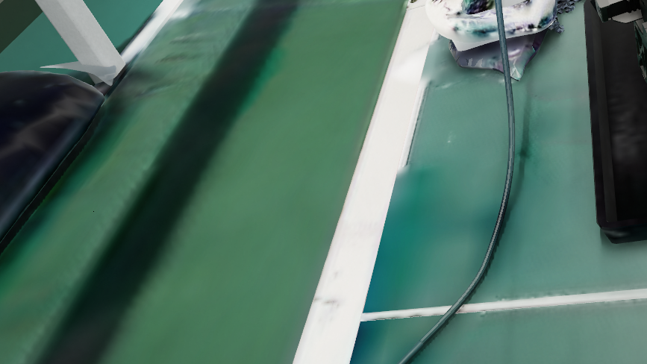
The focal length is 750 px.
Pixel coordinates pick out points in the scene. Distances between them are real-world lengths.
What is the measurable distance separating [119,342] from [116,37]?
609 mm

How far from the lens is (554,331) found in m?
0.362

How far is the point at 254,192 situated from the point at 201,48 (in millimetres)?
341

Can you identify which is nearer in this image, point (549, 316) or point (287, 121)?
point (549, 316)

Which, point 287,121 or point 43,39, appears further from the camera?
point 43,39

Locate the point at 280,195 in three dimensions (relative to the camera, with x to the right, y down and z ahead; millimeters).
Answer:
(-33, 10, 563)

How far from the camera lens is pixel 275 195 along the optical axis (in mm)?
566

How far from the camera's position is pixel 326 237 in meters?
0.501

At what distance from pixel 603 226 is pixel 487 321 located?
77mm

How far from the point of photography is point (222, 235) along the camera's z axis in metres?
0.556

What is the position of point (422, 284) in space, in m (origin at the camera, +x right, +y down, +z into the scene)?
(0.056, 0.058, 0.424)

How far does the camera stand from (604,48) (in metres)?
0.514

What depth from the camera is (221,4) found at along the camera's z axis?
0.954 m

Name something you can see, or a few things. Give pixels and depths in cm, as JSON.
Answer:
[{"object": "cord", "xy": [456, 306], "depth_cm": 39.6}]

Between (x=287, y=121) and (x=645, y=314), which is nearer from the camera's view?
(x=645, y=314)

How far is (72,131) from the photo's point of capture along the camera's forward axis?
0.770m

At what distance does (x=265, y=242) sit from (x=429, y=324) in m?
0.163

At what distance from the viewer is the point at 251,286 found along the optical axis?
0.495 metres
